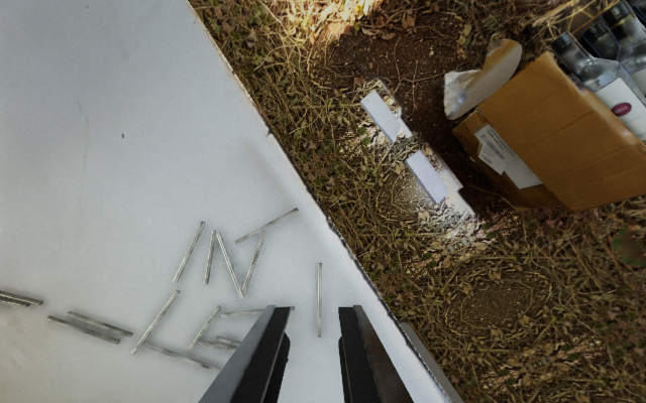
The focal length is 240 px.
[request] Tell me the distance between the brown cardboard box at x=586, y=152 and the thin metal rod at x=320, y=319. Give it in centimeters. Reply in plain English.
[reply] A string stretched from the brown cardboard box at x=586, y=152 to the thin metal rod at x=320, y=319 would measure 66.1 centimeters.
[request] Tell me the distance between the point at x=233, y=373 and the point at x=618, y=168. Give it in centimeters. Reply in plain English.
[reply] A string stretched from the point at x=233, y=373 to the point at x=618, y=168 would measure 72.7 centimeters.
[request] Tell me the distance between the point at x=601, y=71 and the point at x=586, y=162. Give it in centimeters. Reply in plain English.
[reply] A string stretched from the point at x=601, y=71 to the point at x=586, y=162 would measure 17.4 centimeters.
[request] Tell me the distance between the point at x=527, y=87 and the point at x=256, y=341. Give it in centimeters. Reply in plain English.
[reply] A string stretched from the point at x=527, y=87 to the point at x=256, y=341 would measure 69.4 centimeters.
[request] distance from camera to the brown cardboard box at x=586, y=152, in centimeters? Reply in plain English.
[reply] The z-distance from the camera to the brown cardboard box at x=586, y=152 is 48.3 centimeters.
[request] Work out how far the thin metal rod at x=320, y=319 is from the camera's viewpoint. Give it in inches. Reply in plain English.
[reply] The thin metal rod at x=320, y=319 has a depth from the camera of 5.8 inches.
